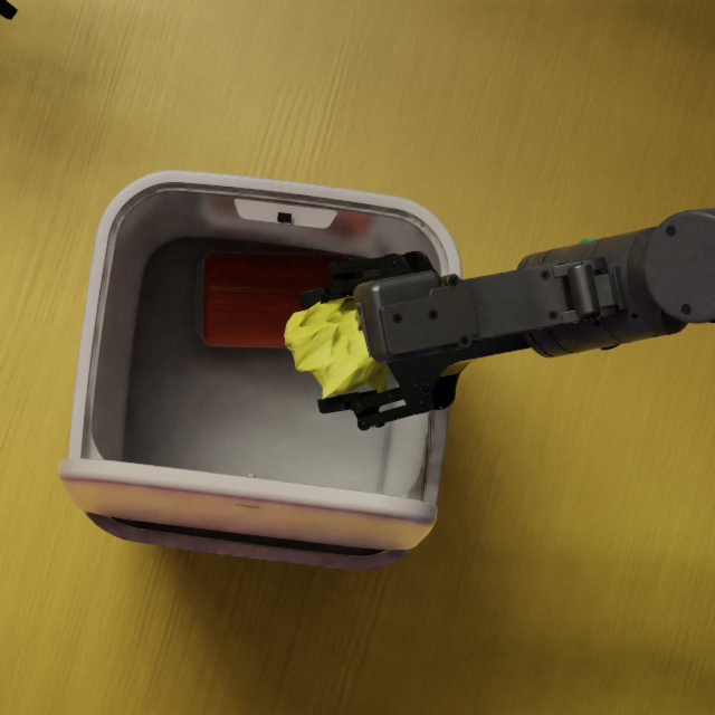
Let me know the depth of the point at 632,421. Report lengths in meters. 1.83 meters
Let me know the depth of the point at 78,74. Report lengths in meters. 1.83 meters
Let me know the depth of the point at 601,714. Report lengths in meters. 1.82 meters
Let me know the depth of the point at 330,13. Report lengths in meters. 1.84 meters
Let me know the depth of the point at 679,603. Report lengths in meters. 1.83 meters
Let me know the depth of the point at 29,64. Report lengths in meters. 1.83 meters
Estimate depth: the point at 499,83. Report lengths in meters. 1.84 meters
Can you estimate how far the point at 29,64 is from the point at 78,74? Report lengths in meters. 0.04 meters
